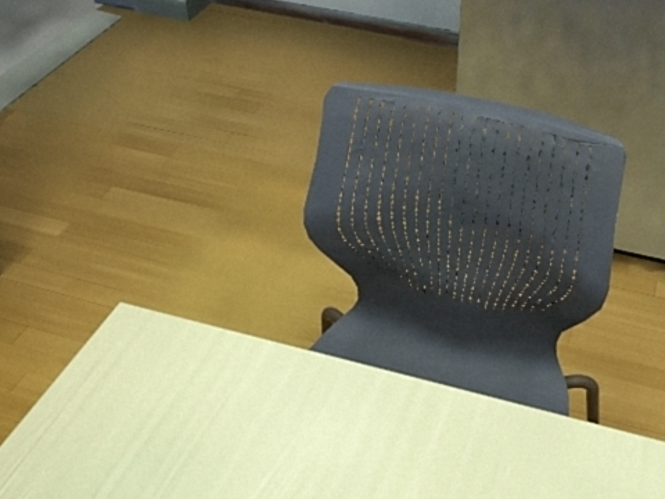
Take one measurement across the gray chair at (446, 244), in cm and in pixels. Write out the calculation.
Real span ~ 45.4 cm
Edges: (303, 218), (610, 274)
Span in pixels = sqrt((610 - 303)**2 + (274 - 218)**2) = 312 px
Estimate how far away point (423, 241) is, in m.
1.219
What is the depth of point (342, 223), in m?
1.196
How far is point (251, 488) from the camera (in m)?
0.807
